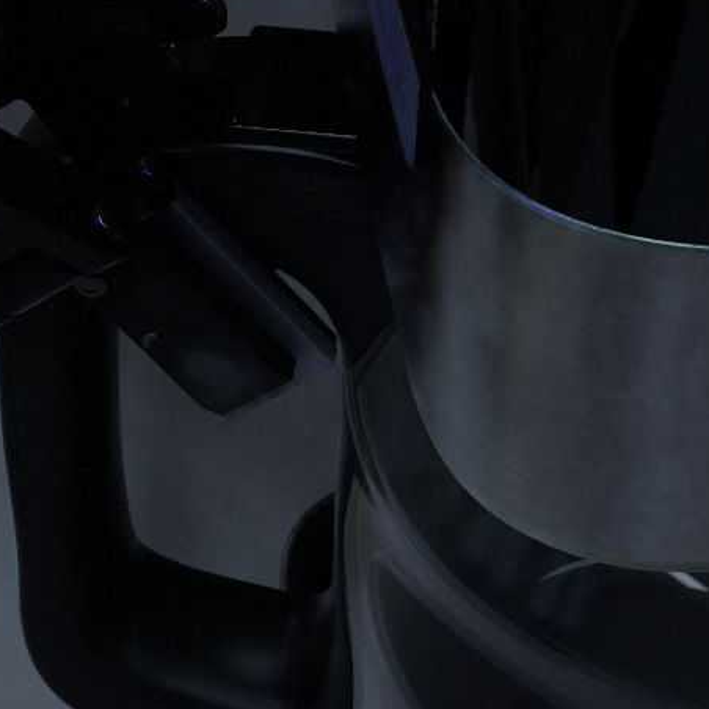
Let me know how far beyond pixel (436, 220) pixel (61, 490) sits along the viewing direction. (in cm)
15
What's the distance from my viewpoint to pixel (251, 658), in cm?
46
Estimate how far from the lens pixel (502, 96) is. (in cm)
25
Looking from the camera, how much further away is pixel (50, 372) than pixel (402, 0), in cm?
13
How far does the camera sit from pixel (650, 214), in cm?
25
